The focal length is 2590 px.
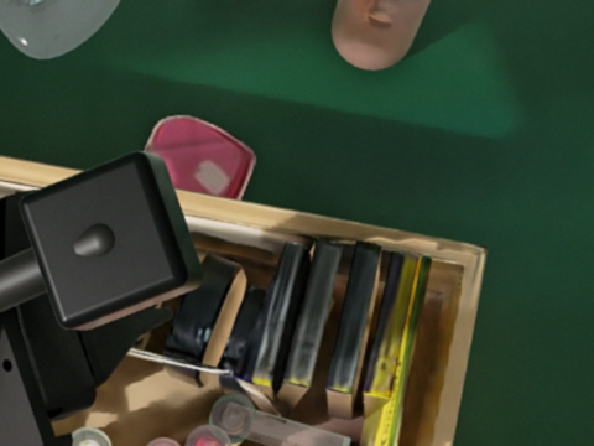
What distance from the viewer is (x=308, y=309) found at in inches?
38.54

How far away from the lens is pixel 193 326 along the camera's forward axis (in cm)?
102.4

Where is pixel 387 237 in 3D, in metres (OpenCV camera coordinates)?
(0.035, 0.006, 1.009)

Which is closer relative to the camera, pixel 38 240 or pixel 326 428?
pixel 38 240

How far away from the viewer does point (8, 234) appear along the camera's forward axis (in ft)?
2.644

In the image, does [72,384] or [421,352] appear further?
[421,352]

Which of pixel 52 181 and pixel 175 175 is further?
pixel 175 175

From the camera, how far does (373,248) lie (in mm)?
985

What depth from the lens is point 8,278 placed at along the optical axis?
2.486ft

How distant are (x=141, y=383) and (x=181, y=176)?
9.1 cm

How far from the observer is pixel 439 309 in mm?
1091

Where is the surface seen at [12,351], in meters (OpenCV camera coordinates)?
(-0.087, 0.039, 0.788)

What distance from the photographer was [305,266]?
992 mm

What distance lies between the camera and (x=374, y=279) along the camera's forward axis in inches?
38.72

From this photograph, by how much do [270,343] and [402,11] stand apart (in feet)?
0.461

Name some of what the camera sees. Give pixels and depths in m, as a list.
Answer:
- yellow card [391, 424]: 0.965 m

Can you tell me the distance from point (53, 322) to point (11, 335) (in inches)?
0.76
